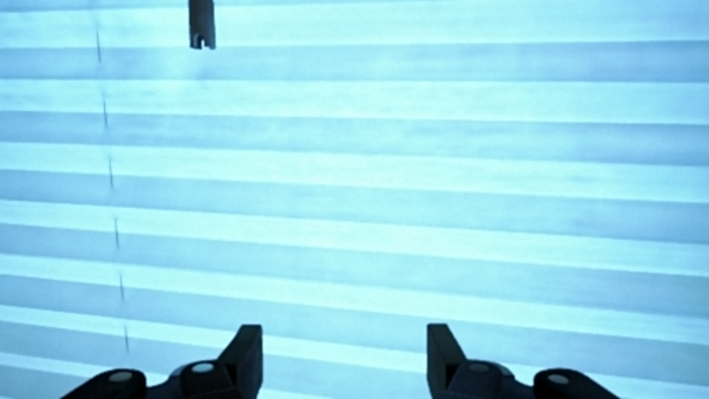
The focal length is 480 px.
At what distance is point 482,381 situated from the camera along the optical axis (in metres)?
0.118

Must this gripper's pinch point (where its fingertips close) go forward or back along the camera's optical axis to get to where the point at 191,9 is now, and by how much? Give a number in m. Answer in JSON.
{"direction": "forward", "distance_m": 0.050}

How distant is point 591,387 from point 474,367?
0.090ft

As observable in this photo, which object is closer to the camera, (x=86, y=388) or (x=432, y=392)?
(x=86, y=388)

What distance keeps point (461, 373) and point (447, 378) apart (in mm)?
12

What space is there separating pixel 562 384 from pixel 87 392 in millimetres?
111

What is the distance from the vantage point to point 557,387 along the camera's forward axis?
11.4cm

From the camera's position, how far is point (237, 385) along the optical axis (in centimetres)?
13.4

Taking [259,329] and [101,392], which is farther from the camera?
[259,329]

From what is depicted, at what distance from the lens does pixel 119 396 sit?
111mm

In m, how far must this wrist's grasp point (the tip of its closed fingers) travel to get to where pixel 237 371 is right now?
0.051

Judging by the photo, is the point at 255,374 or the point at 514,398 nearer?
the point at 514,398

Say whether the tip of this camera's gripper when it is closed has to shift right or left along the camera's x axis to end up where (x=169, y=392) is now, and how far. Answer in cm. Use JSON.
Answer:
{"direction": "left", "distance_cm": 4.4}

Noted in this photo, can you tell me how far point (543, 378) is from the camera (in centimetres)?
11.8

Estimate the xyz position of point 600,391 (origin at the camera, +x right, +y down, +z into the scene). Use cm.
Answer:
(5.7, 4.4, 11.2)

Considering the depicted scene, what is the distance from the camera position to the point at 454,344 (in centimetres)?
14.8

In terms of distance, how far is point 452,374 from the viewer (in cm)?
13.3

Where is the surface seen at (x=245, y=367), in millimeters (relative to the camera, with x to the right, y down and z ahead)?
(-32, 50, 143)

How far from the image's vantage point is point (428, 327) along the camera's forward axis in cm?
16.5

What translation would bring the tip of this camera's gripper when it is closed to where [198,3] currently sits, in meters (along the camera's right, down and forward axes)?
(-0.069, -0.145, 0.049)

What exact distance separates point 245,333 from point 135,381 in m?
0.045

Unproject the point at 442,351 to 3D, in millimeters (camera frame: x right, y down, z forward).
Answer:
(26, 45, 143)

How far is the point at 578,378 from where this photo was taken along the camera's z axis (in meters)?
0.118

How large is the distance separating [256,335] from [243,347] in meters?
0.012
